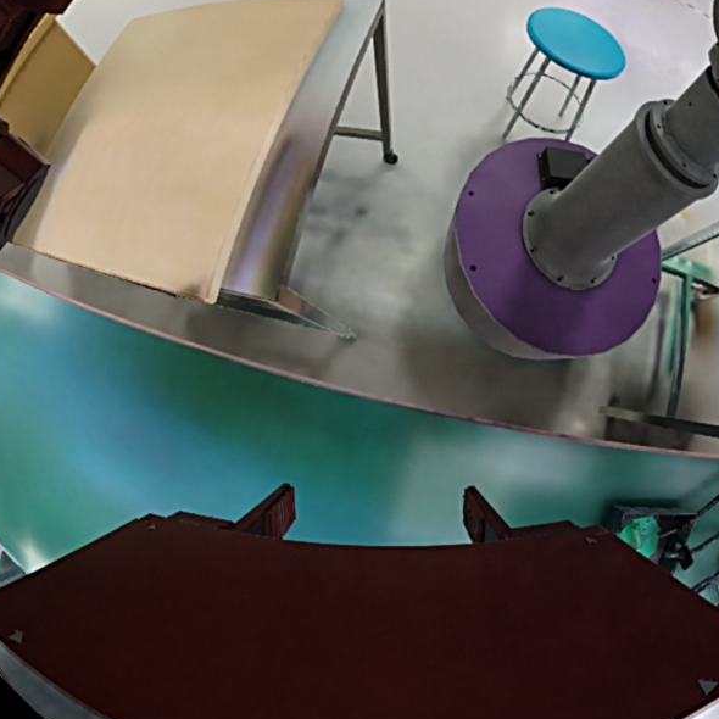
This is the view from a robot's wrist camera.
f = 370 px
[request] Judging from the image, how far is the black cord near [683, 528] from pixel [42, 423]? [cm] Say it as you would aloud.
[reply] sixty-three centimetres
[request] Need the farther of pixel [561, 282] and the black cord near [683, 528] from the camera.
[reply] pixel [561, 282]
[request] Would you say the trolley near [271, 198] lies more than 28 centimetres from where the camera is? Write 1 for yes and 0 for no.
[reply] 1
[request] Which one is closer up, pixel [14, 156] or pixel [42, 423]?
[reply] pixel [14, 156]
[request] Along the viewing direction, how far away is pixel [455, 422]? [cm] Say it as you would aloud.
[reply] twenty-six centimetres
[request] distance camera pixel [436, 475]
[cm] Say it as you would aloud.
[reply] twenty-six centimetres
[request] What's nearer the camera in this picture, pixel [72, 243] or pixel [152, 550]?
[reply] pixel [152, 550]
